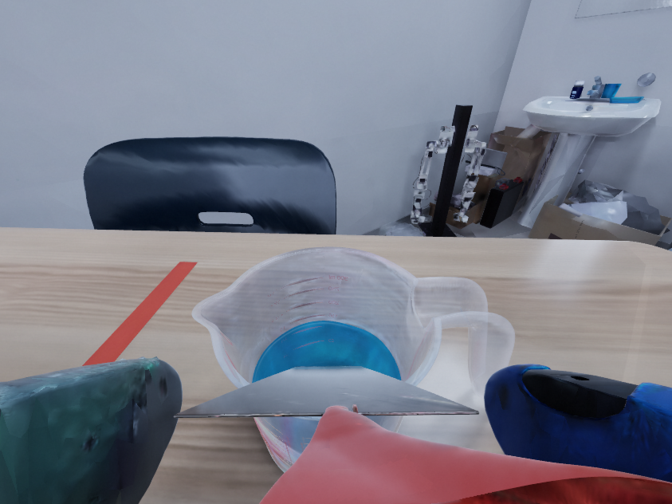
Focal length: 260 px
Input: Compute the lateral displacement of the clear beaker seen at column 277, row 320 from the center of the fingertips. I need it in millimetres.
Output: 35 millimetres left.
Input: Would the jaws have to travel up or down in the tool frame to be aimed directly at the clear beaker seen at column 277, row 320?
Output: Down.
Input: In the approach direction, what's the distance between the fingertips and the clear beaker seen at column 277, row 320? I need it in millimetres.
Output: Approx. 92 millimetres.
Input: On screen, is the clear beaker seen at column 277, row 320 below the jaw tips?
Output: No.
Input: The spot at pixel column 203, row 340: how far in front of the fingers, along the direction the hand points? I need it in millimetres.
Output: Approx. 134 millimetres.
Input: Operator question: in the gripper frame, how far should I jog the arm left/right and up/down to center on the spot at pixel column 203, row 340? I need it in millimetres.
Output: 101 millimetres left and 56 millimetres down.
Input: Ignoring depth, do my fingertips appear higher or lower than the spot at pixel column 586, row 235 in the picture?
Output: Lower.
